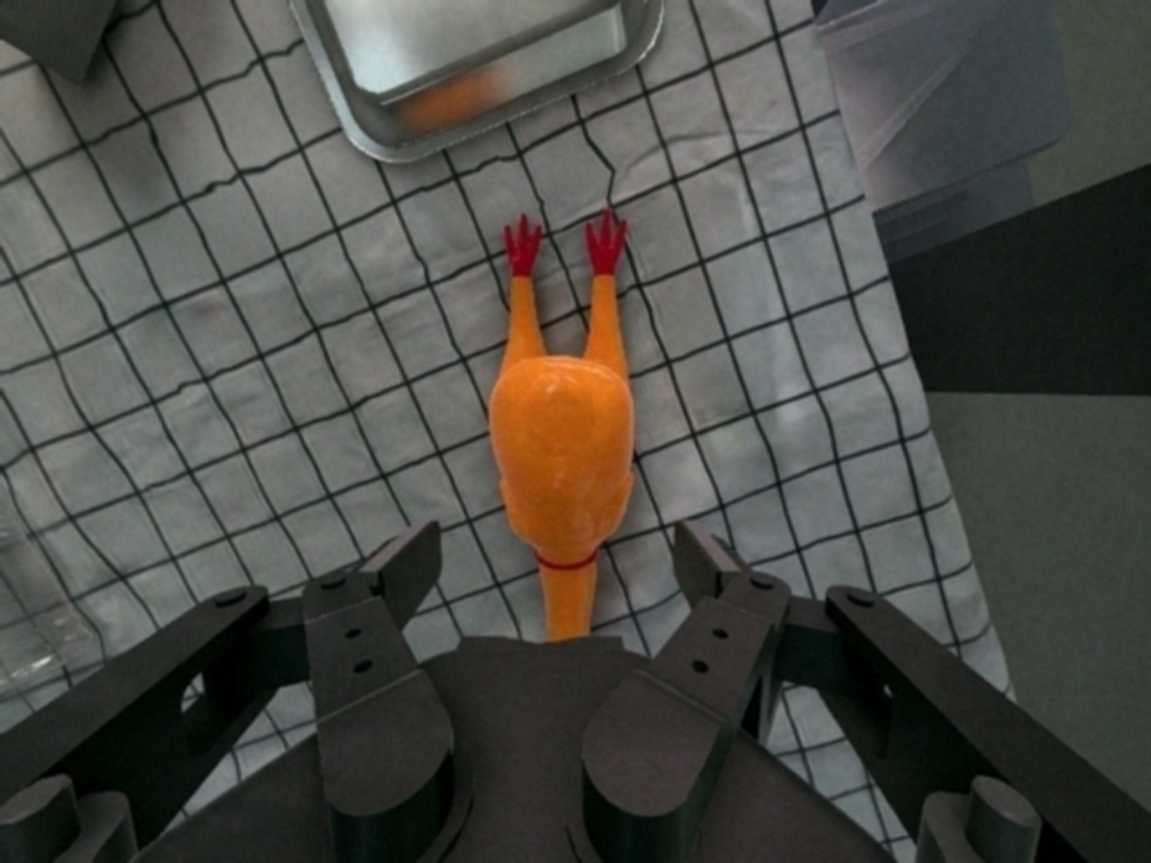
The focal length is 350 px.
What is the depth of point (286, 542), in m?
0.23
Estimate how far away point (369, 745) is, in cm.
3.8
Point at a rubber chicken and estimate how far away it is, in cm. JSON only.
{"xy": [562, 414], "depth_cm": 14.5}
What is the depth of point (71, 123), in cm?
19.9
